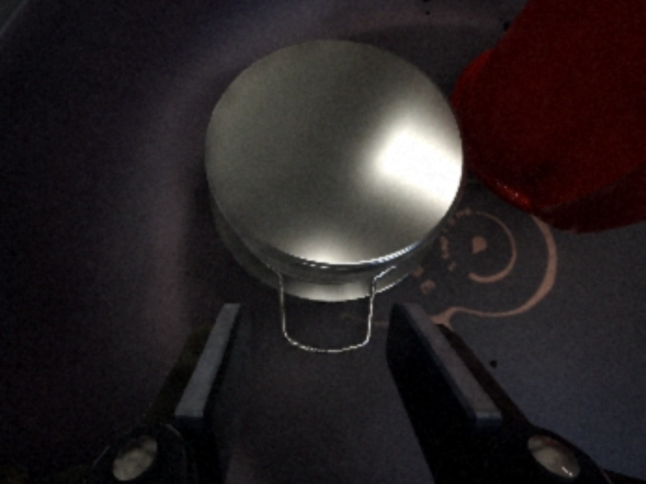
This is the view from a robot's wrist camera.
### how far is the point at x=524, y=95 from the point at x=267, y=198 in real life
~90 millimetres.

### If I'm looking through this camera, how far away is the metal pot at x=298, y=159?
~87 millimetres.

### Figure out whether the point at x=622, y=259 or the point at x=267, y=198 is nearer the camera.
The point at x=267, y=198.

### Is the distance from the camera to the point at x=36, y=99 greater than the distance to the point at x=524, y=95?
No.

